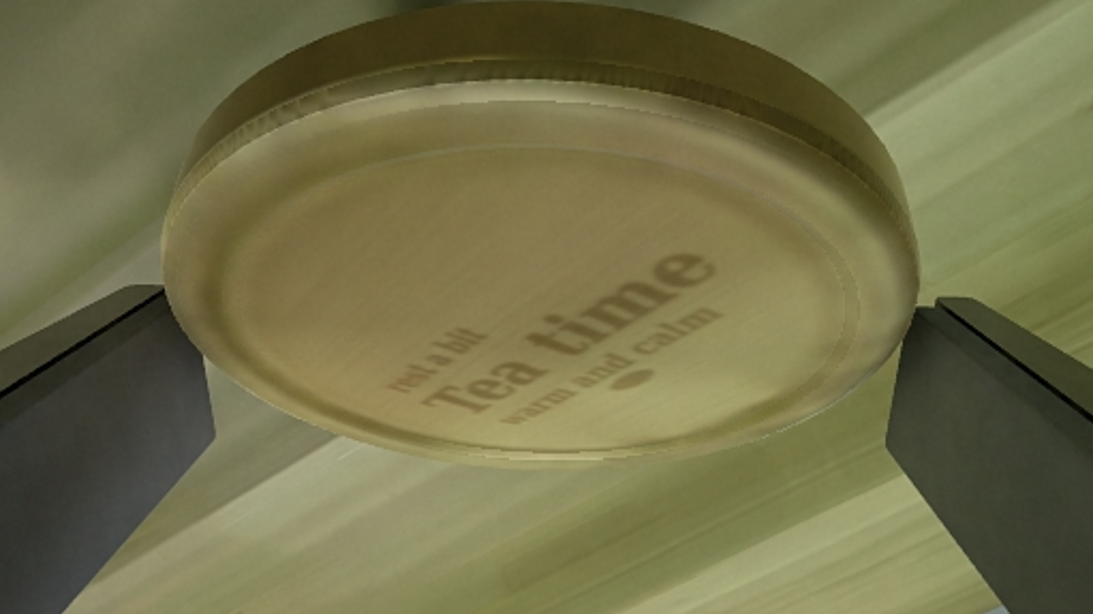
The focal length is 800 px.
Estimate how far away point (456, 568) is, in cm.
26.0
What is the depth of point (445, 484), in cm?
23.0
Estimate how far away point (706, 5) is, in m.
0.149
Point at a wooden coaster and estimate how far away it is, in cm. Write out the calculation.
Location: (542, 223)
Endpoints: (160, 235), (914, 235)
Size in the image = 914 - 160 = 754 px
True size ≈ 6.4 cm
Distance = focal length × true size / size in the image = 800 × 6.4 / 754 = 6.8 cm
